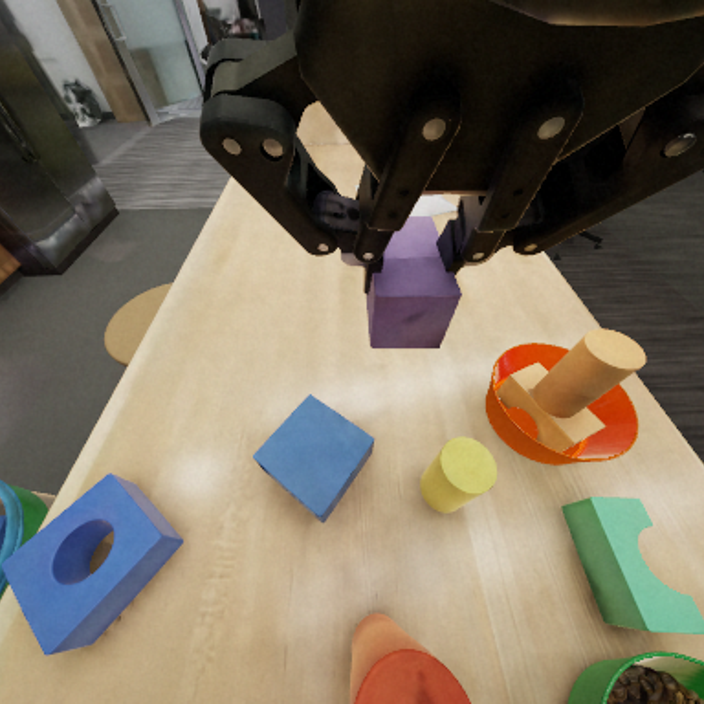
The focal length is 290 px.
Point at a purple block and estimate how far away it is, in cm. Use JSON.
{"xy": [411, 307], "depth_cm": 13.1}
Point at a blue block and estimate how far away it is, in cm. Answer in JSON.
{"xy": [43, 572], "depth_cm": 19.5}
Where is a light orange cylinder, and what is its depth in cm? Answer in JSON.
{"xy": [576, 385], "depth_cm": 22.4}
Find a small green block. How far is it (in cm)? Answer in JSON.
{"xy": [642, 602], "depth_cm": 18.3}
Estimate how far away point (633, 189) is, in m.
0.084
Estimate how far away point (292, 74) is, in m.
0.064
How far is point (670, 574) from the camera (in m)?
0.222
